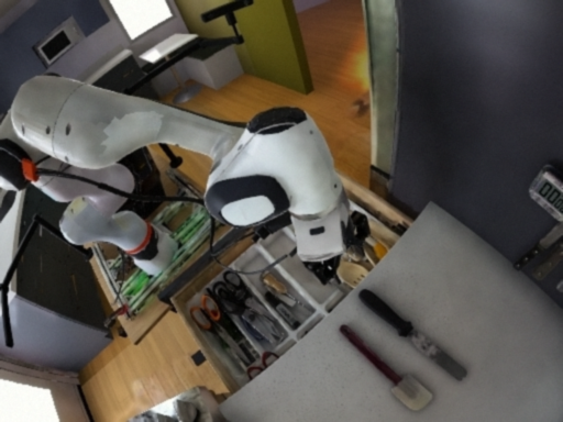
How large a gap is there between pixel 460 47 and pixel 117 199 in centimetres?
77.0

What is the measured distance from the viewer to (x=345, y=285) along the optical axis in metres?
0.65

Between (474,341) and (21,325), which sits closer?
(474,341)

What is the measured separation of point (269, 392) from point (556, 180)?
0.61m

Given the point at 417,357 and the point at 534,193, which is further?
the point at 417,357

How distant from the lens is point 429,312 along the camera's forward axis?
45.3 centimetres

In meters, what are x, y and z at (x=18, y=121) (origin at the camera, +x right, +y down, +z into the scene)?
(-0.338, -0.115, 0.213)

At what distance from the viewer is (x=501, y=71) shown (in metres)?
0.25

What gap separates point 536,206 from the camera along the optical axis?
0.32 metres

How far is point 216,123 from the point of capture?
15.43 inches

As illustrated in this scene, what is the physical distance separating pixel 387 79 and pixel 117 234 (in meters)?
0.75

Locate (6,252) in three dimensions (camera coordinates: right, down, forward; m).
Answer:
(-1.687, 0.252, 1.014)

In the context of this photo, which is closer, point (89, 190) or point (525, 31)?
point (525, 31)

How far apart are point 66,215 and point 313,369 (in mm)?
675

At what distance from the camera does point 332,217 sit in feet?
1.16

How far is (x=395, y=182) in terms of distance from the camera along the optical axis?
66.4 centimetres

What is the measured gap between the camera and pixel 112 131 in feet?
0.89
